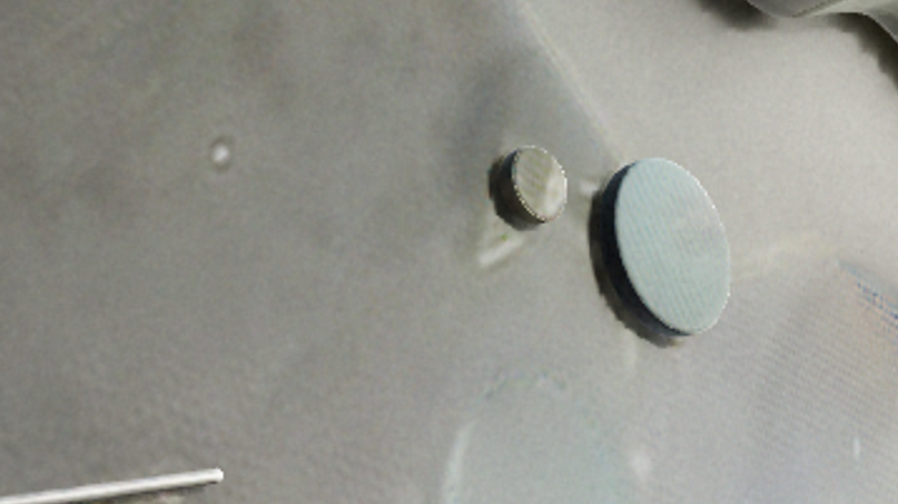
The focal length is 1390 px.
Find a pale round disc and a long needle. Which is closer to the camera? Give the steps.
Pale round disc: at (683, 239), depth ≈ 16.1 cm
Long needle: at (141, 487), depth ≈ 10.3 cm
Depths: 10.3 < 16.1
Answer: long needle
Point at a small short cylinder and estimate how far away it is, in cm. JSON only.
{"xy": [545, 179], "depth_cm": 14.6}
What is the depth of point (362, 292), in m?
0.127
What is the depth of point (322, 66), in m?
0.130
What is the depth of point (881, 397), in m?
0.192
